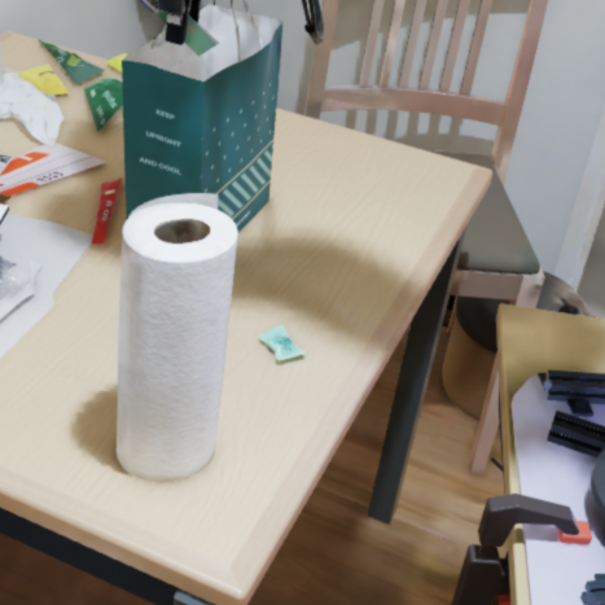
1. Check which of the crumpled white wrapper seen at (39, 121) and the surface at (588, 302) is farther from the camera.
the surface at (588, 302)
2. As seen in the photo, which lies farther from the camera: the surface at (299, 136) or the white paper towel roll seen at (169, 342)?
the surface at (299, 136)
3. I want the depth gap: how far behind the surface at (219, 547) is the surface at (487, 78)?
1.26 m
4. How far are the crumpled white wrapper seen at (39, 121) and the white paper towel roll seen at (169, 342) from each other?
0.78 m
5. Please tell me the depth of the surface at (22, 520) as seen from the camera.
1.09 m
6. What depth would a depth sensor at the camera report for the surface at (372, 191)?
1.59 m
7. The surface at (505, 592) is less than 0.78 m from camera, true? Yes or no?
no
